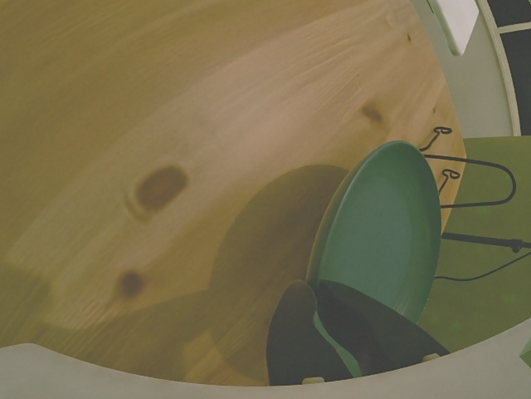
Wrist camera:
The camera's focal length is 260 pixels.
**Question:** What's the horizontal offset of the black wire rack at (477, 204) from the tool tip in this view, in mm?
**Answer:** 226 millimeters to the right.

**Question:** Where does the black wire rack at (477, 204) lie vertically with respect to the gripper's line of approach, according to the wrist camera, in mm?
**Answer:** 41 millimeters up.

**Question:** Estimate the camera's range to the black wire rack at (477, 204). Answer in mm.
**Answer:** 233 millimeters.

